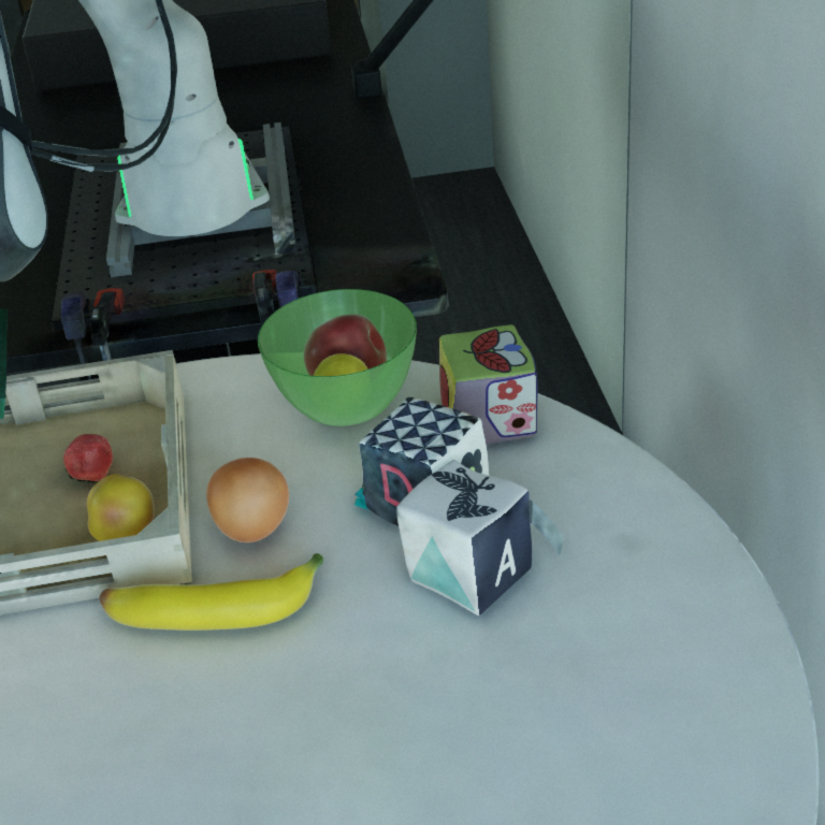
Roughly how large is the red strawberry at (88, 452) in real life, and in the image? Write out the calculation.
Actual size ≈ 4.5 cm
Edge pixels: (88, 433), (88, 482)
Size in the image = 482 - 433 = 49 px
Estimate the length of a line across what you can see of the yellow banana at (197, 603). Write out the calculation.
Actual size ≈ 16.4 cm
Edge pixels: (112, 618), (312, 585)
Size in the image = √((312 - 112)² + (618 - 585)²) = 203 px
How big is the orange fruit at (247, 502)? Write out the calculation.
Actual size ≈ 7.3 cm
Edge pixels: (247, 457), (247, 542)
Size in the image = 542 - 457 = 85 px
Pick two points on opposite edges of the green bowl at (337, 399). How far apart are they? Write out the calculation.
Actual size ≈ 15.0 cm
Edge pixels: (262, 357), (412, 357)
Size in the image = 412 - 262 = 150 px
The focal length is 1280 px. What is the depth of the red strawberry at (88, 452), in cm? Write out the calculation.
Distance = focal length · actual size / size in the image = 1280 · 4.5 / 49 = 117.6 cm
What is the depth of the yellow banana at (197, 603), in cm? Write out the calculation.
Distance = focal length · actual size / size in the image = 1280 · 16.4 / 203 = 103.4 cm
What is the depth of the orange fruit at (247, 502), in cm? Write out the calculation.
Distance = focal length · actual size / size in the image = 1280 · 7.3 / 85 = 109.9 cm
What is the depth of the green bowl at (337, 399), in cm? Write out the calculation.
Distance = focal length · actual size / size in the image = 1280 · 15.0 / 150 = 128.0 cm
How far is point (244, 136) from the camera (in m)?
1.82
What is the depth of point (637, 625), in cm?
101.1
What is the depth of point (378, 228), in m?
1.60
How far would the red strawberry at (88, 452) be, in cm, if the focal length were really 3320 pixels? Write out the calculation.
Distance = focal length · actual size / size in the image = 3320 · 4.5 / 49 = 304.9 cm
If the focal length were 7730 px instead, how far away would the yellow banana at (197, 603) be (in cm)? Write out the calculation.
Distance = focal length · actual size / size in the image = 7730 · 16.4 / 203 = 624.5 cm
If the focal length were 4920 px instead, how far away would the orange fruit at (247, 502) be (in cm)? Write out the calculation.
Distance = focal length · actual size / size in the image = 4920 · 7.3 / 85 = 422.5 cm
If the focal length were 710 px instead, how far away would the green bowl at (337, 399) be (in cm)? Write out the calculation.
Distance = focal length · actual size / size in the image = 710 · 15.0 / 150 = 71.0 cm
